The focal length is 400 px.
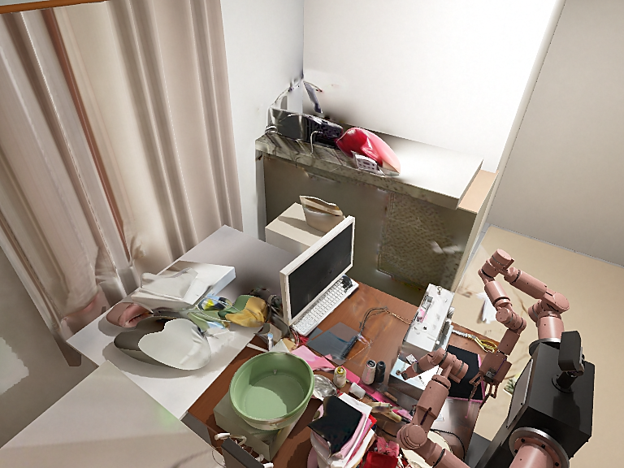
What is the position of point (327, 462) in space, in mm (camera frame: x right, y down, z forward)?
(53, 762, 1327)

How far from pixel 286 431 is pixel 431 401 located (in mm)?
596

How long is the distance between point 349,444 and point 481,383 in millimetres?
708

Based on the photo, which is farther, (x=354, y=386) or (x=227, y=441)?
(x=354, y=386)

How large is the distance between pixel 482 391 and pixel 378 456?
0.565 m

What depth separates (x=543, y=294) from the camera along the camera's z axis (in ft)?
5.257

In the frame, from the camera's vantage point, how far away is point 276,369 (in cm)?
160.2

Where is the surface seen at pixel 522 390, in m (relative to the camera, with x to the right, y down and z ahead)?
(0.745, 0.553, 1.408)

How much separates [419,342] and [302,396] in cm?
49.7

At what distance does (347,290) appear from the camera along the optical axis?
6.999 ft

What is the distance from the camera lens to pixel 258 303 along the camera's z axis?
2.018m

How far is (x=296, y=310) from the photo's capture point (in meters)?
1.854

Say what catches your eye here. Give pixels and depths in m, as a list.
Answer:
- computer monitor [309, 282]: 1.850 m
- green plastic basin [264, 411]: 1.475 m
- white box [199, 282]: 2.063 m

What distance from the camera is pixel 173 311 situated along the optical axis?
2.003 metres

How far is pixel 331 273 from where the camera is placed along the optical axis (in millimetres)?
2008

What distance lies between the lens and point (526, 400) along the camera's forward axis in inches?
51.39

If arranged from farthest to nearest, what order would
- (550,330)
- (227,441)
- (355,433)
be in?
(550,330) > (355,433) > (227,441)

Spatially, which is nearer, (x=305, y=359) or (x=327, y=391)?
(x=327, y=391)
